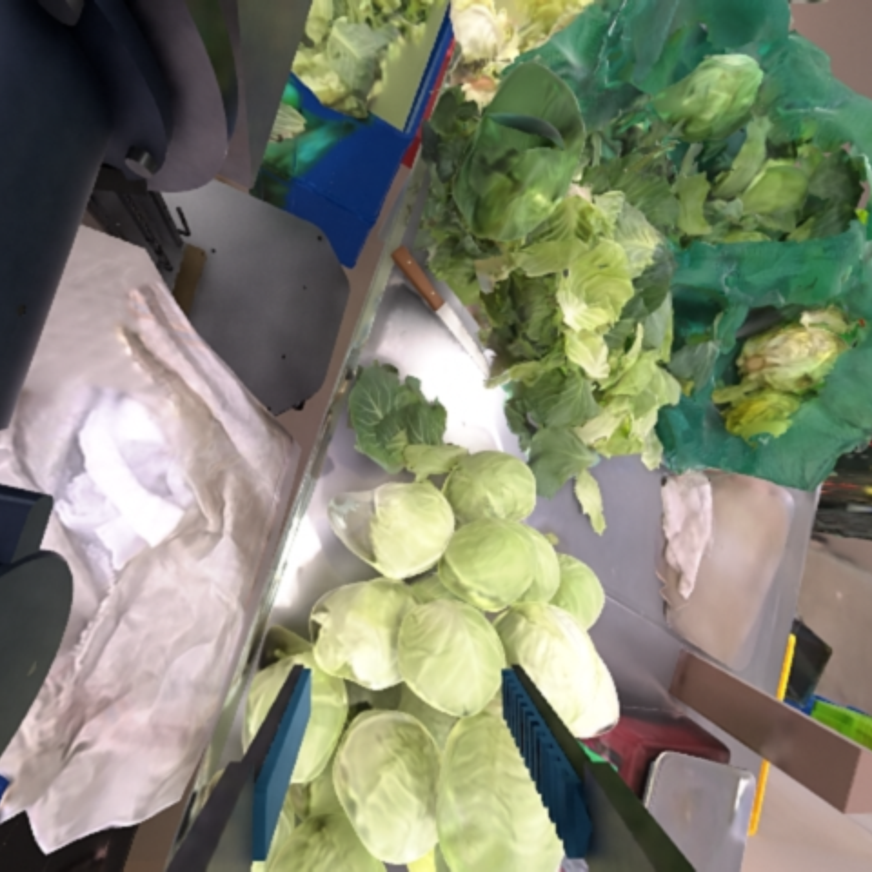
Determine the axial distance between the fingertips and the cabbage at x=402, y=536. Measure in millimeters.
291 millimeters
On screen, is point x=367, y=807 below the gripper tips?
yes
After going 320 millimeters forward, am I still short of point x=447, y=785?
no
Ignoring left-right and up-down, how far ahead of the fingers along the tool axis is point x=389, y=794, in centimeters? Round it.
24 centimeters
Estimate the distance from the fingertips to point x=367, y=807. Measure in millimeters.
349 millimeters
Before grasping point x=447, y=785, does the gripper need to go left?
no
